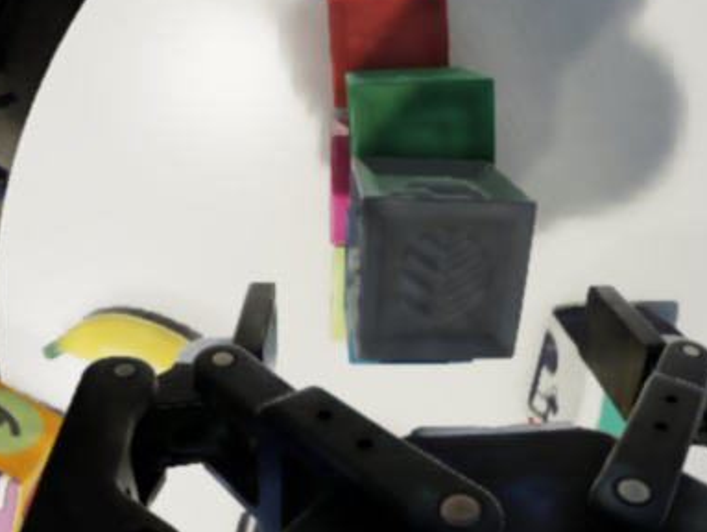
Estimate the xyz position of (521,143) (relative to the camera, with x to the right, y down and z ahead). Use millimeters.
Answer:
(96, -68, 334)

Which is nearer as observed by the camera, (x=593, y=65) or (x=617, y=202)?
(x=593, y=65)

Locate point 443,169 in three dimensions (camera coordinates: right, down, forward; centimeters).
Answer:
(3.4, -3.5, 22.3)

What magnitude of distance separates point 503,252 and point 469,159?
2.20 inches

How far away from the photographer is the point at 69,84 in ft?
1.010

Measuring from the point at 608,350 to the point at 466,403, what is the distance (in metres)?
0.261

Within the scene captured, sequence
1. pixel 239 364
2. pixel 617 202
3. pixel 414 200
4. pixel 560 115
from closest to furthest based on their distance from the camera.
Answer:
pixel 239 364 → pixel 414 200 → pixel 560 115 → pixel 617 202

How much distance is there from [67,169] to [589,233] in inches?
12.47

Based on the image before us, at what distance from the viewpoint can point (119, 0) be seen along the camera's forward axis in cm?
29.2

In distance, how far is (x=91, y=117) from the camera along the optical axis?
1.037 feet

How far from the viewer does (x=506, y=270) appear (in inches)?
7.46

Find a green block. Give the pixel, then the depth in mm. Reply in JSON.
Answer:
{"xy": [394, 109], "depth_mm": 221}

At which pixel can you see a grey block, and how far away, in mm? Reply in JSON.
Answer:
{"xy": [416, 218], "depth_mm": 181}

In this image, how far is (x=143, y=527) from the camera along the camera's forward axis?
71 millimetres

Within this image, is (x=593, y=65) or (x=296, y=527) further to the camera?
(x=593, y=65)

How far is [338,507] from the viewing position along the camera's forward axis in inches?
3.27

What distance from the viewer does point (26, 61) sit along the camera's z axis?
97.6cm

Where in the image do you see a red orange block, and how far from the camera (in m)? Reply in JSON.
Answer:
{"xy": [364, 13], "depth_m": 0.256}

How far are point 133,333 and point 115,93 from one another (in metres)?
0.139

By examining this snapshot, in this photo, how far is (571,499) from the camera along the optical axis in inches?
3.33
